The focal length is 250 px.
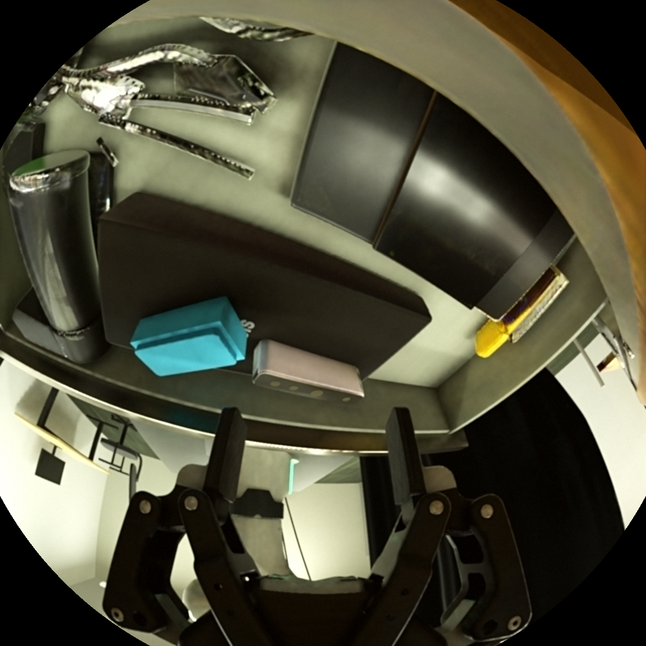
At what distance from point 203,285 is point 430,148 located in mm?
129

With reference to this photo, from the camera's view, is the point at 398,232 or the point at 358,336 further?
the point at 358,336

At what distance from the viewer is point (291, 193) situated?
108mm

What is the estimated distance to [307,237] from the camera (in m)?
0.15

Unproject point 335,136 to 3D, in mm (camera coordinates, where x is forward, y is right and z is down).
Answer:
(88, 6, -80)

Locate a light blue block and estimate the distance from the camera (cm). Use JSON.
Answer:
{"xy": [186, 332], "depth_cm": 11.6}

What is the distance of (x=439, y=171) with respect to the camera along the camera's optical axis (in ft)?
0.31

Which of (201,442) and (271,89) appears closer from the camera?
(271,89)

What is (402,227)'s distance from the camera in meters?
0.12

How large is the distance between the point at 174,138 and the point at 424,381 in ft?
1.01

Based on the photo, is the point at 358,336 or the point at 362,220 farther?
the point at 358,336

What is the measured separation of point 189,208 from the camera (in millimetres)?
117

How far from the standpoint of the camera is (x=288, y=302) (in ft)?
0.45

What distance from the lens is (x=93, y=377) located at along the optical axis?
0.14 metres

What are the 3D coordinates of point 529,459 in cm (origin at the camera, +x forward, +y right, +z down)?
(44.0, 54.8, 36.2)

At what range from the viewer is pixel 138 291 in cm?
11.5

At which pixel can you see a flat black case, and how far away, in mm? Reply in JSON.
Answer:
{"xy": [238, 231], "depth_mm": 122}

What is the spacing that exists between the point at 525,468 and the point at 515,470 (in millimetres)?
37

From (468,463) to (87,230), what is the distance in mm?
979
